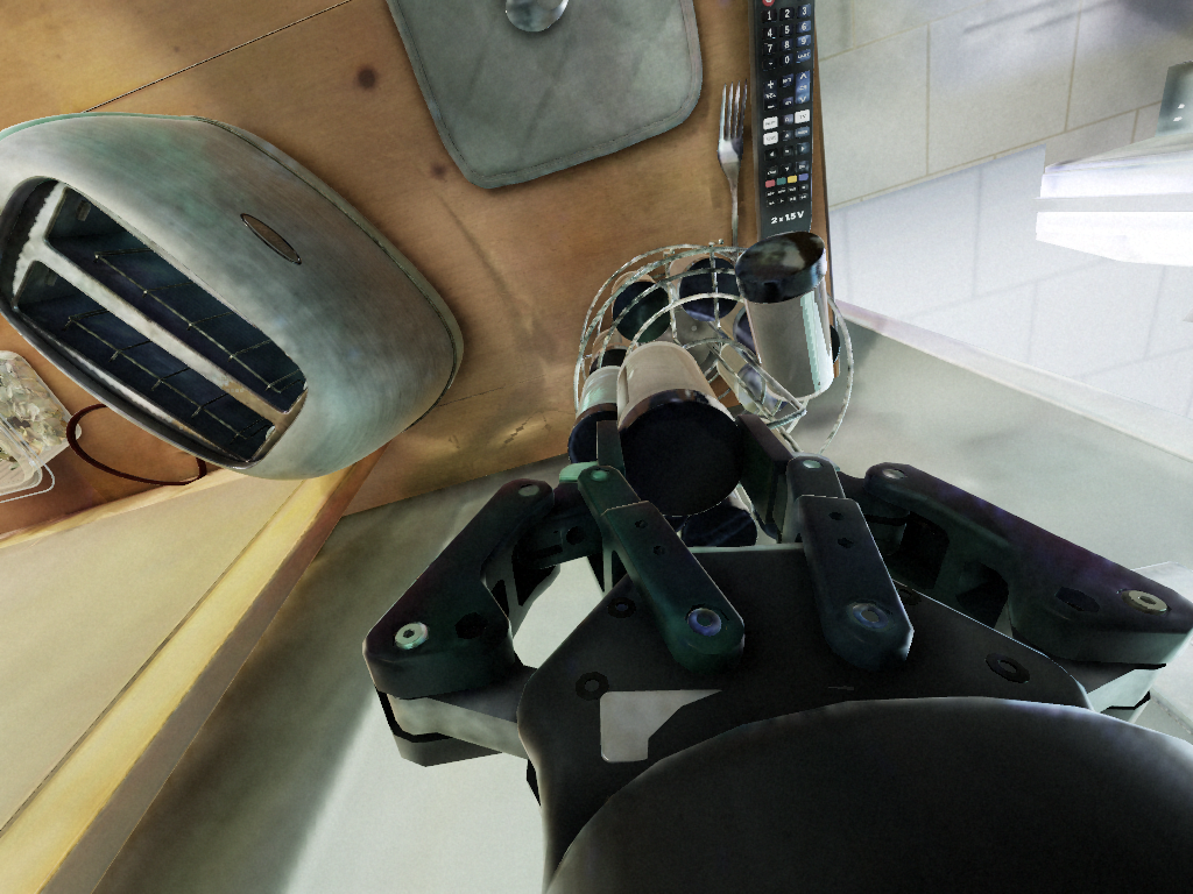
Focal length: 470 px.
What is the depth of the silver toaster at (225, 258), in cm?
33.0
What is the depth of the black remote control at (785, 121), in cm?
35.4
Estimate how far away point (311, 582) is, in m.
0.483
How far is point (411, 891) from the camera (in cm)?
21.6
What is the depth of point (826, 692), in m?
0.068
